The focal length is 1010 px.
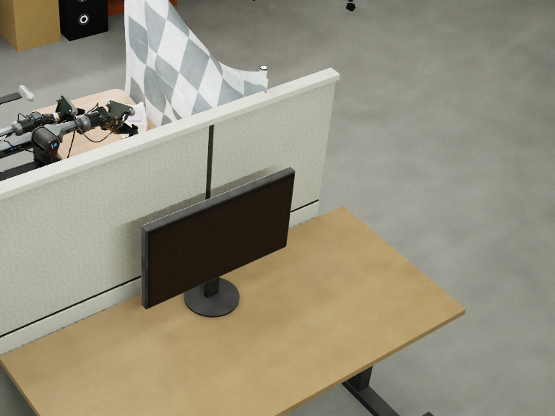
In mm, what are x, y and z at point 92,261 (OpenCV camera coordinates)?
(-625, 182, 3414)

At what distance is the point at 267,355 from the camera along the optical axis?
3425 mm

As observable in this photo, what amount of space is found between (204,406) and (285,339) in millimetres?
411

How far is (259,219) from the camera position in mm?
3472

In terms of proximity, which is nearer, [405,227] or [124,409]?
[124,409]

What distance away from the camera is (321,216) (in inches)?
158.39

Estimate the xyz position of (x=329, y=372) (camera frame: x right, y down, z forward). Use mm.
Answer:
(174, 553, 3391)

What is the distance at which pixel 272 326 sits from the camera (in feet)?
11.596

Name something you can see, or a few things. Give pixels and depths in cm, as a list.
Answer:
- monitor (261, 222): 348.4 cm

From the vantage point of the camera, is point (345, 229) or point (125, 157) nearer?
point (125, 157)

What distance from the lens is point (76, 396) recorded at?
10.575 ft

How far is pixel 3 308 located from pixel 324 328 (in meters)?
1.093

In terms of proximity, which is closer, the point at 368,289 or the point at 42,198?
the point at 42,198

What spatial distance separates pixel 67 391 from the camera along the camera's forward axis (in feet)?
10.616

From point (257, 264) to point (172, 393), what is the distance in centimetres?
69.5

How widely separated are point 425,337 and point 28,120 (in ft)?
6.519

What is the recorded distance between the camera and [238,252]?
3.499m

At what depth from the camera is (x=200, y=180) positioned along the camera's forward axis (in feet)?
11.568
